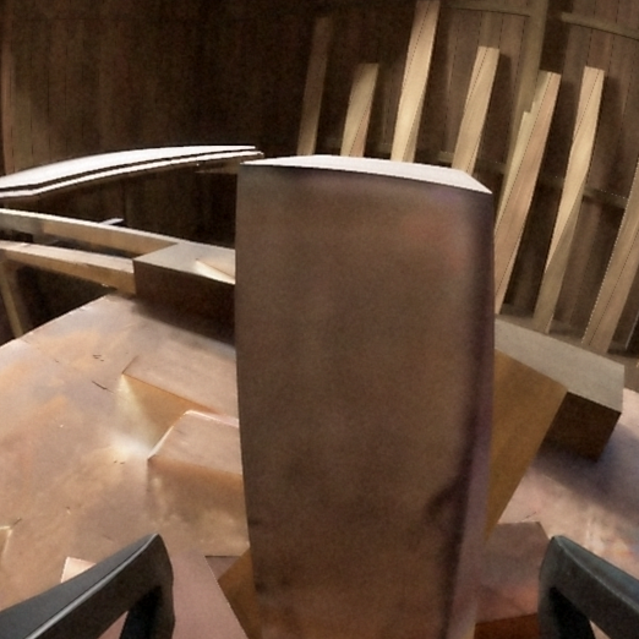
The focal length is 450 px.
- Of the point at [80, 223] and the point at [244, 475], which has the smaller depth?
- The point at [244, 475] is nearer the lens.
- Nearer to camera: the point at [336, 557], or the point at [518, 637]?
- Going with the point at [336, 557].
- Is it the point at [544, 424] or the point at [455, 457] that's closer to the camera?
- The point at [455, 457] is nearer.
- What's the distance from my viewpoint to the point at [147, 582] (m)?
- That's 0.076 m.
